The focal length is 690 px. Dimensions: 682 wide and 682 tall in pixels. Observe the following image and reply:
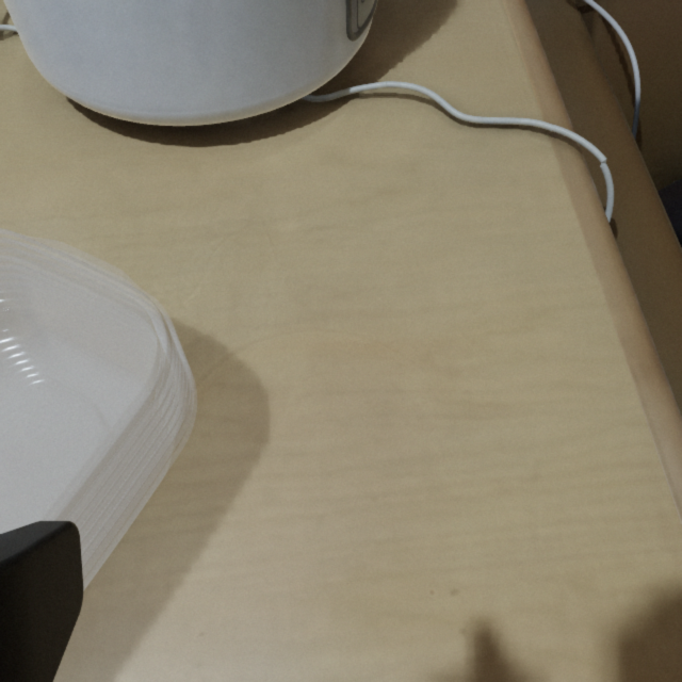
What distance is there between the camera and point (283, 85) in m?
0.455

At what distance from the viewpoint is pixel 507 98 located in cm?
50.9

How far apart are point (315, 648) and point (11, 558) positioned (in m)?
0.267

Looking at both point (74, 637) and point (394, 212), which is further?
point (394, 212)

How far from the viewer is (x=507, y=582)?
31.6cm

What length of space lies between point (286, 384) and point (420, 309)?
9.1cm

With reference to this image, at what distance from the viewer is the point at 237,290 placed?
0.414 meters

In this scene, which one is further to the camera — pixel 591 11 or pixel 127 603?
pixel 591 11

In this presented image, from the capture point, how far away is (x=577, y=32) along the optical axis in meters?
0.687

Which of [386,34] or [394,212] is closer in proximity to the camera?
[394,212]

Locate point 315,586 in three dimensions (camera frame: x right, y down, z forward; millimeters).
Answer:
(-12, 113, 317)

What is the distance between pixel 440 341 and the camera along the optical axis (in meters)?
0.390

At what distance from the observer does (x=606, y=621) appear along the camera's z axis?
305 mm

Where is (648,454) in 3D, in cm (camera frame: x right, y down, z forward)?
(15.6, 5.7, 34.9)

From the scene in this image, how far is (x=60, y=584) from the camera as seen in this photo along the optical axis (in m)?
0.072

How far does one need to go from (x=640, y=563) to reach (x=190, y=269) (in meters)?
0.294

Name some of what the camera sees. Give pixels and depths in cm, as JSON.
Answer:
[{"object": "rice cooker power cord", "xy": [570, 135], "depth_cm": 47.0}]

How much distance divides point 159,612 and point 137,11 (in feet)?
1.056
